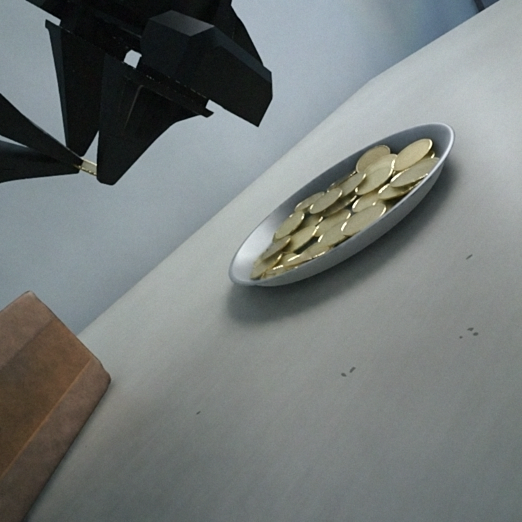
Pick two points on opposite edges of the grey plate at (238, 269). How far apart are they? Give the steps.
Actual size ≈ 18.2 cm
Edge pixels: (233, 283), (455, 135)
Size in pixels = √((455 - 233)² + (283 - 135)²) = 267 px
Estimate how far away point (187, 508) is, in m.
0.159
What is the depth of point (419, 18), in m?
1.096
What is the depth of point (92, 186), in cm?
68.6
